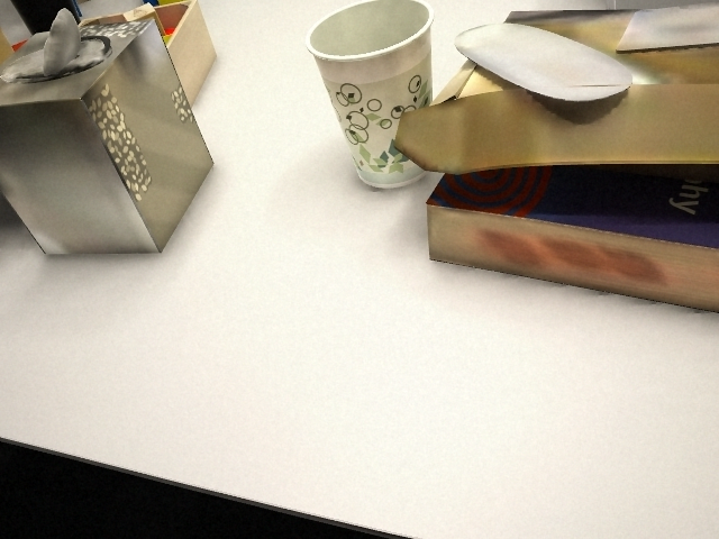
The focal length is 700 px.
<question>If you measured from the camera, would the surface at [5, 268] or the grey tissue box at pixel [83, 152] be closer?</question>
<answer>The grey tissue box at pixel [83, 152]</answer>
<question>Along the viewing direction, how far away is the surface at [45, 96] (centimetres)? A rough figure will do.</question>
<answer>44 cm</answer>
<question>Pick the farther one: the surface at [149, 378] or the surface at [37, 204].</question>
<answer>The surface at [37, 204]</answer>
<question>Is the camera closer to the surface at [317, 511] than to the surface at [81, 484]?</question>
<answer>Yes</answer>
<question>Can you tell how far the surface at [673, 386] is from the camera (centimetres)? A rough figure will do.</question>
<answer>35 cm</answer>
